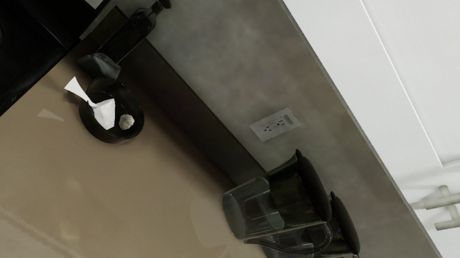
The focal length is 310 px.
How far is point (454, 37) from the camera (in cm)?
30.4
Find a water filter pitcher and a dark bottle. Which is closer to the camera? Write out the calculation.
Water filter pitcher: at (297, 203), depth ≈ 74.0 cm
Dark bottle: at (144, 25), depth ≈ 62.4 cm
Compare the depths: 62.4 < 74.0
Closer to the camera: dark bottle
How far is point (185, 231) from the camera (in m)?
0.740
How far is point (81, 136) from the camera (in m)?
0.618
